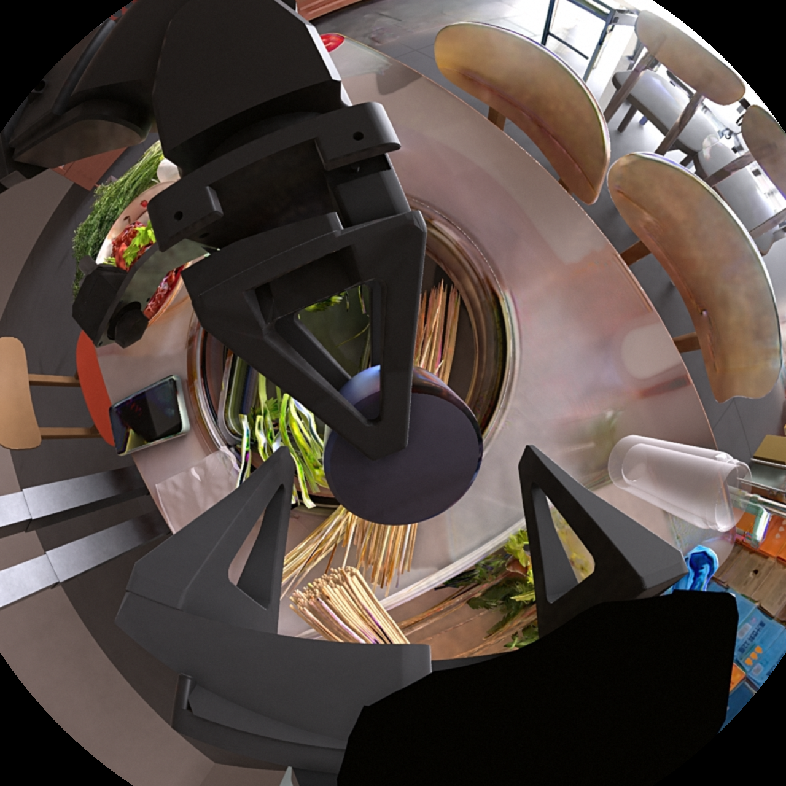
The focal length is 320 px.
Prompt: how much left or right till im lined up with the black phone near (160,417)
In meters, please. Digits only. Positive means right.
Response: -0.313

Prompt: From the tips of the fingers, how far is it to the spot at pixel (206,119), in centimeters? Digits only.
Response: 13.7

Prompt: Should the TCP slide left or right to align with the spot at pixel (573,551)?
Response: right

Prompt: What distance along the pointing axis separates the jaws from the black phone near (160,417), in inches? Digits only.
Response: 6.8

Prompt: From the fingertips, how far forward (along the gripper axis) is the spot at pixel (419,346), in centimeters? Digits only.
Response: 20.1

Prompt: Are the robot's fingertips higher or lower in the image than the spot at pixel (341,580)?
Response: Higher.

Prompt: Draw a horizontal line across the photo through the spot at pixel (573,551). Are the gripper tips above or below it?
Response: Above.

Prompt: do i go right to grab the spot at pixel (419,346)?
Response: Yes.

